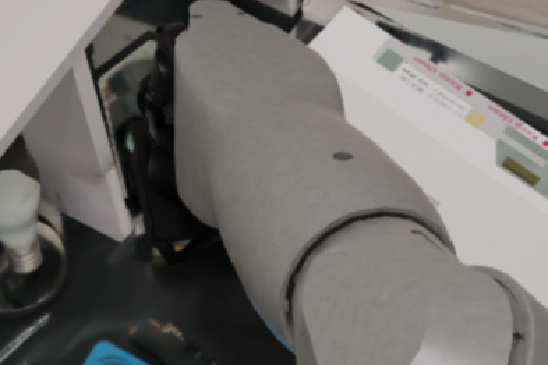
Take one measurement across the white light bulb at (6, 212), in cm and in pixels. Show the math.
Real size ≈ 6.9 cm
Endpoints: (5, 170), (8, 261)
Size in pixels = √((8 − 5)² + (261 − 170)²) = 91 px
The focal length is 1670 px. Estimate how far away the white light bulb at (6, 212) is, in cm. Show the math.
Depth = focal length × real size / size in pixels = 1670 × 6.9 / 91 = 126.6 cm
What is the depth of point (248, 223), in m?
0.849
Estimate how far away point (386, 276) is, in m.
0.720
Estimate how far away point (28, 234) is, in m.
1.252
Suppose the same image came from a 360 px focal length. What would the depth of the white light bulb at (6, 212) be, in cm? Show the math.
Depth = focal length × real size / size in pixels = 360 × 6.9 / 91 = 27.3 cm
